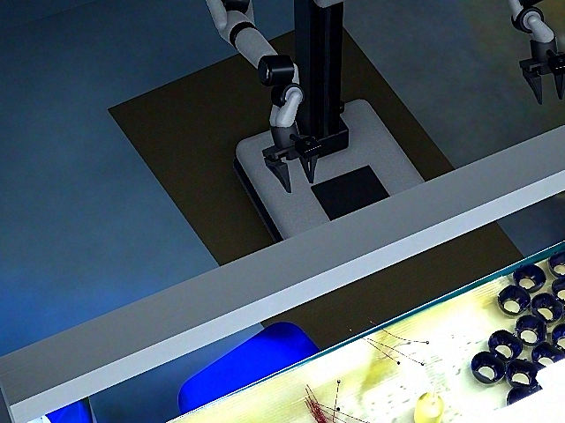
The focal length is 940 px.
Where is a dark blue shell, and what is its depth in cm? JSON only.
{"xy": [477, 363], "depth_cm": 186.0}
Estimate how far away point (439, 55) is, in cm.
344.7
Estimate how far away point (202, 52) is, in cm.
349.4
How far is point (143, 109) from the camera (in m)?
3.319
